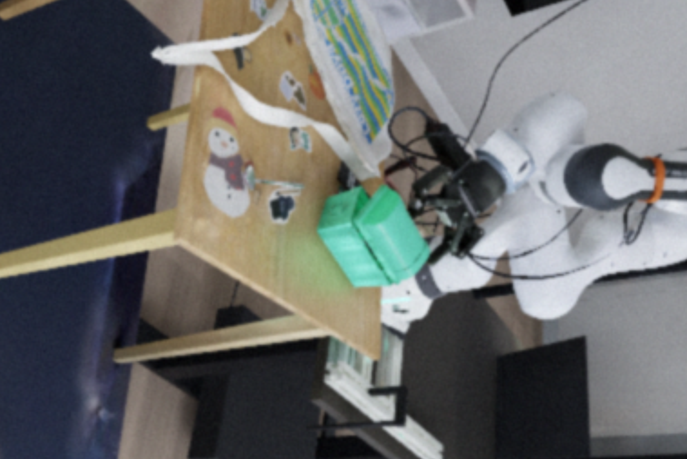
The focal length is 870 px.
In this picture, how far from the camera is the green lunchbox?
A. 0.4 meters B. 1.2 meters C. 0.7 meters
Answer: B. 1.2 meters
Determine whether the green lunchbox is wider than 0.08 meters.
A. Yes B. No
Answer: A. Yes
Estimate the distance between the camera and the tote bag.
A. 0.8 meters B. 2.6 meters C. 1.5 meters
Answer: C. 1.5 meters
